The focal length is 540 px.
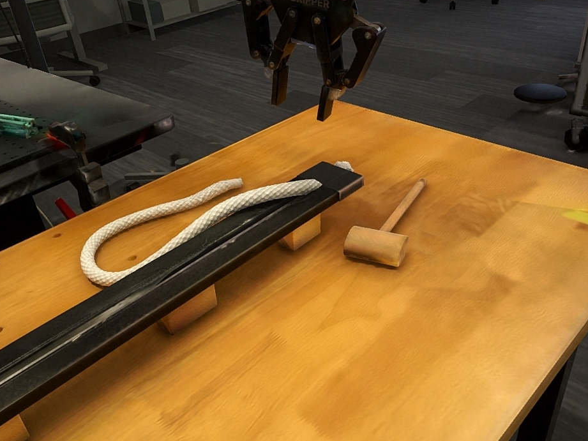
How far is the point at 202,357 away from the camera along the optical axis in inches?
20.29

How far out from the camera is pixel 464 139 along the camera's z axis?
0.850 metres

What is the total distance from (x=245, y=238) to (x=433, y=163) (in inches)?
13.89

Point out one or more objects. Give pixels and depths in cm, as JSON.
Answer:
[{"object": "long black beam", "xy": [64, 341], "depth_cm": 48.0}, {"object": "wooden mallet", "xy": [361, 237], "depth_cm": 60.4}, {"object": "white rope", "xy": [86, 264], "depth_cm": 63.2}]

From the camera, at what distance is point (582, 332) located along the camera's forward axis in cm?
50.9

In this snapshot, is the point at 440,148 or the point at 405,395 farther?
the point at 440,148

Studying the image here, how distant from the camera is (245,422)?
0.449 metres

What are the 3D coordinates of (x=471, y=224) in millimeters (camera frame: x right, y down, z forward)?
(217, 5, 655)

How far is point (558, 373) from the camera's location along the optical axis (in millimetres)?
797

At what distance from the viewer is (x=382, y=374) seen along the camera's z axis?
47.7 centimetres

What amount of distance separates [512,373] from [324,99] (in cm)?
30.6

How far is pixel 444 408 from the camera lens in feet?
1.450

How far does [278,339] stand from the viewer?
1.724 feet

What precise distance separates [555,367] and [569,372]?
0.411 meters

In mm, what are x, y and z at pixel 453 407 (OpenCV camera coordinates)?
(132, 155, 442)

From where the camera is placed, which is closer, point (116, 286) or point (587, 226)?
point (116, 286)

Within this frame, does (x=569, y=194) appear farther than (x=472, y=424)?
Yes

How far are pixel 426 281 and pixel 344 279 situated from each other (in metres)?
0.088
